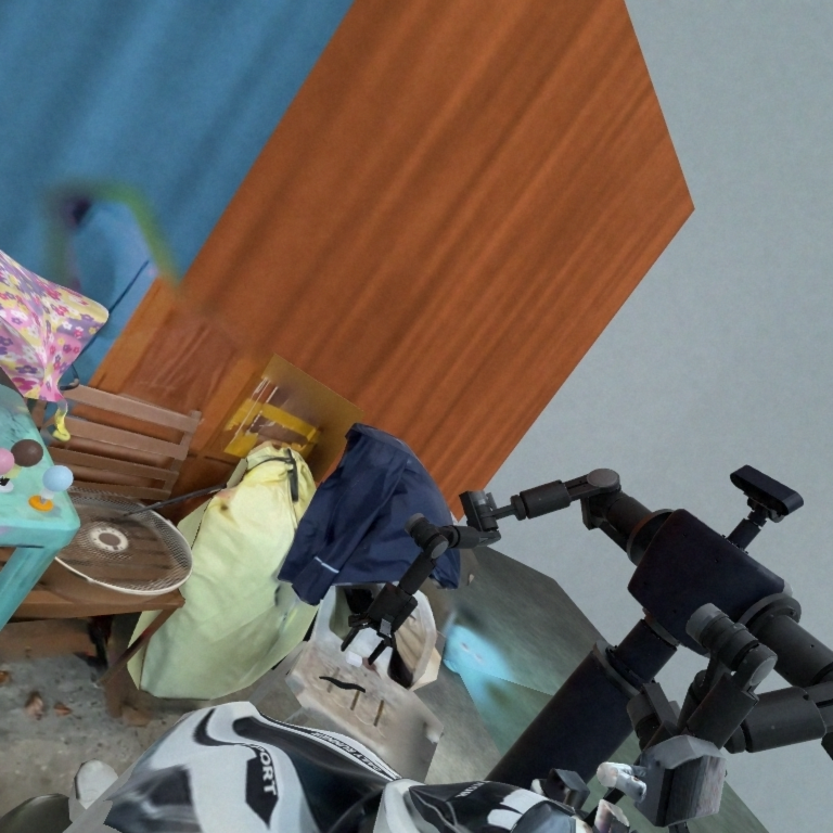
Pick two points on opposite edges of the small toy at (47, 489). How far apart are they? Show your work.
Actual size ≈ 8.1 cm
Opposite edges: (33, 508), (66, 467)
Size in pixels = sqrt((66 - 33)^2 + (508 - 467)^2) = 53 px
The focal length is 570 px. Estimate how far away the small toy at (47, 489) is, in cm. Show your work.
Distance from the camera = focal length * actual size / size in pixels = 570 * 8.1 / 53 = 87.1 cm
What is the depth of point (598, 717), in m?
1.319
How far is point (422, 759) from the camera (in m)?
1.224
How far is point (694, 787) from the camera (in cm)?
60.5
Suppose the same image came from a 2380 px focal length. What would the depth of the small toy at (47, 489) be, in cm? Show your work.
Distance from the camera = focal length * actual size / size in pixels = 2380 * 8.1 / 53 = 363.7 cm
